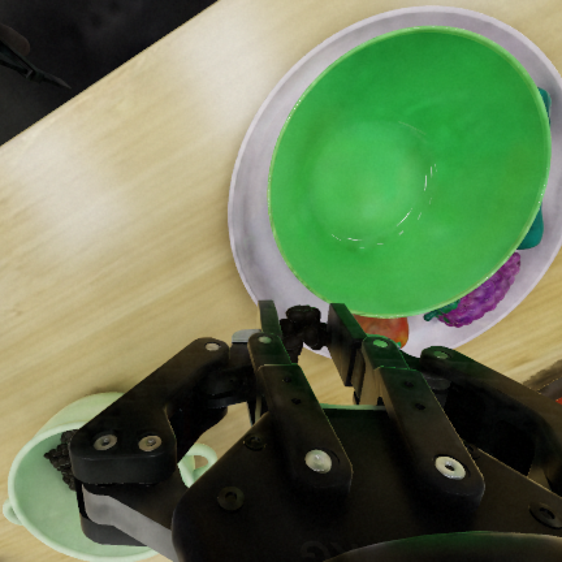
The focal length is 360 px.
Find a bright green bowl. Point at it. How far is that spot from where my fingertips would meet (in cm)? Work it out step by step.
Where the fingertips would meet: pixel (300, 319), depth ≈ 17.2 cm
Bright green bowl: pixel (439, 189), depth ≈ 25.7 cm
Ahead = object depth - fingertip depth = 25.7 - 17.2 = 8.5 cm
Right of the fingertips ≈ 11.5 cm
Down from the fingertips ≈ -8.4 cm
Distance = sqrt(ahead^2 + right^2 + down^2) = sqrt(8.5^2 + 11.5^2 + (-8.4)^2) = 16.6 cm
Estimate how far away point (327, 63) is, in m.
0.236
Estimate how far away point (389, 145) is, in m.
0.254
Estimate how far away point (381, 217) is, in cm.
27.1
